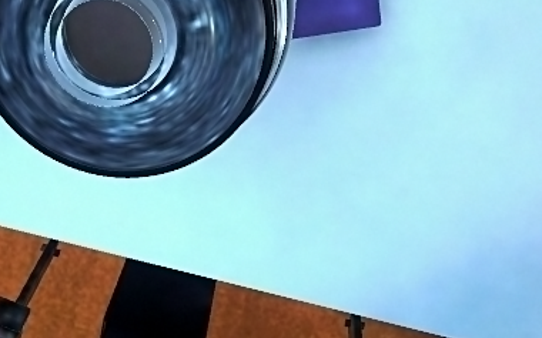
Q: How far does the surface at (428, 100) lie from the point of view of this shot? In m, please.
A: 0.490
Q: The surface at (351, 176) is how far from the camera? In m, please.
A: 0.505
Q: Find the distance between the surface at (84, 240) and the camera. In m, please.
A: 0.522
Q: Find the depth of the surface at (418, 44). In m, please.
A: 0.481
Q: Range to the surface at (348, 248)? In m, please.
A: 0.518
